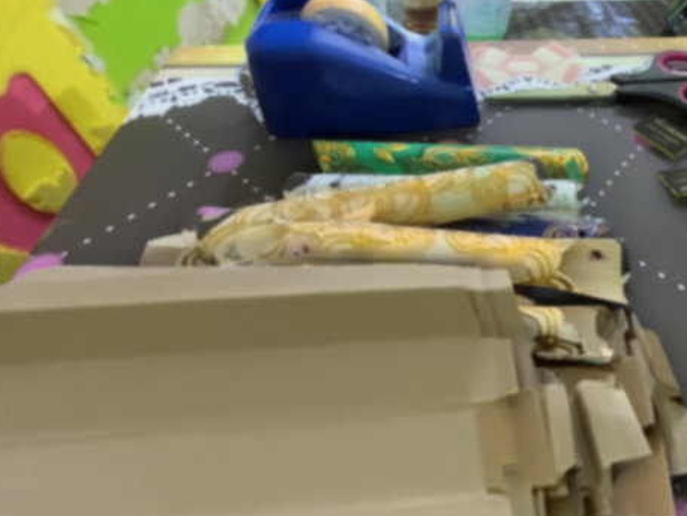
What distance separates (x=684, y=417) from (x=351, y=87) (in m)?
0.171

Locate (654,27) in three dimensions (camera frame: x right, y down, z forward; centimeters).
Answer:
(52.5, -39.1, 61.2)

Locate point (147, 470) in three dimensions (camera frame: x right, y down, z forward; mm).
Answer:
(-36, 43, 132)

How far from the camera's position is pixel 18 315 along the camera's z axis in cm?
16.7

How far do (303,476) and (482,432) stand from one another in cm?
4.0

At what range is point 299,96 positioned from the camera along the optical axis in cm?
20.7

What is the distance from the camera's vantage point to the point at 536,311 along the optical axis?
13.2 centimetres

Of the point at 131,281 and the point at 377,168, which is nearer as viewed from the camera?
the point at 131,281

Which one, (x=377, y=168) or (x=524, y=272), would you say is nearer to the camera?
(x=524, y=272)

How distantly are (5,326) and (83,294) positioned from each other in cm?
1.7

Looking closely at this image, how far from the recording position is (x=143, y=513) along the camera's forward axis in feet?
0.416

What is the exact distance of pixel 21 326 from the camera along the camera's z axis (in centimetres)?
16.4

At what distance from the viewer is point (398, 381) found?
0.414 ft

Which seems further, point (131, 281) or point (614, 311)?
point (131, 281)

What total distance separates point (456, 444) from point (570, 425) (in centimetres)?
2.8

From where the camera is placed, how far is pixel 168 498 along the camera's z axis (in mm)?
127

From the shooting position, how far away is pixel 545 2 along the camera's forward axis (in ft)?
2.336
